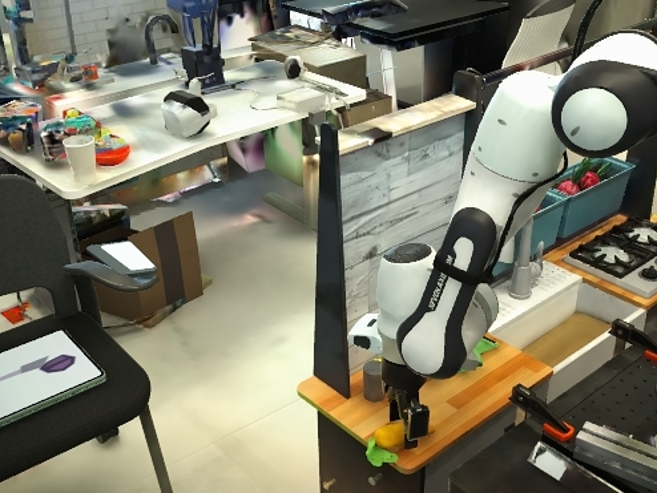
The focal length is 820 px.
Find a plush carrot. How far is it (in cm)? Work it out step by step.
Pixel: (375, 455)
Edge pixels: (385, 425), (385, 462)
Span in the image = 462 - 425 = 37 px
True span ≈ 5.9 cm
Depth = focal length * true span / span in the image = 820 * 5.9 / 37 = 130.8 cm
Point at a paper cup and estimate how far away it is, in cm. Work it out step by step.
Pixel: (85, 164)
Edge pixels: (78, 135), (82, 185)
Span in the image = sqrt((82 - 78)^2 + (185 - 135)^2) = 50 px
True span ≈ 13.5 cm
Depth = focal length * true span / span in the image = 820 * 13.5 / 50 = 221.4 cm
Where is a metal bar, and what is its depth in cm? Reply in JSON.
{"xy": [597, 487], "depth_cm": 106.8}
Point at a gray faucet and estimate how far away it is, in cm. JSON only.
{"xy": [523, 259], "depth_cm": 171.2}
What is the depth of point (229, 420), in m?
2.270
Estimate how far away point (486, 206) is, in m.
0.999
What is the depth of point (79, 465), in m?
2.121
